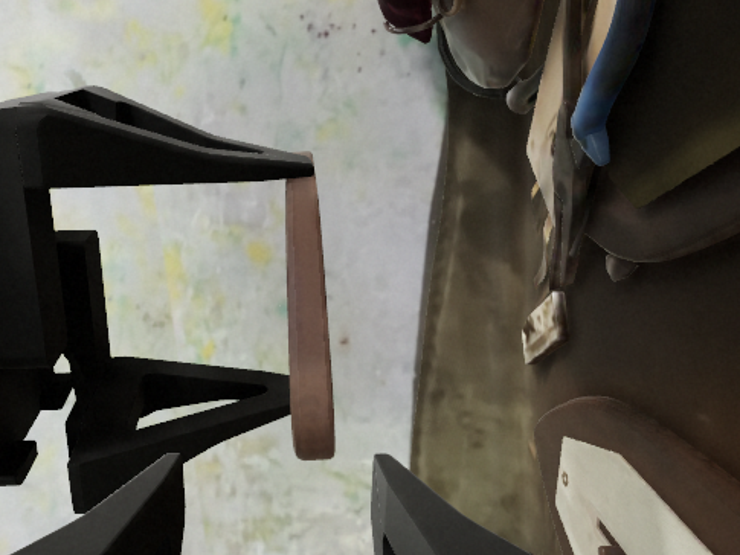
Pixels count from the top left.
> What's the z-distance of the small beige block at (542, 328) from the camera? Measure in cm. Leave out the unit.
40
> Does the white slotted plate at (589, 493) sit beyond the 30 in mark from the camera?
No
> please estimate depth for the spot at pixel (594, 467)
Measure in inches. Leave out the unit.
13
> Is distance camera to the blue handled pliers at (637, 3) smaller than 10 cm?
No
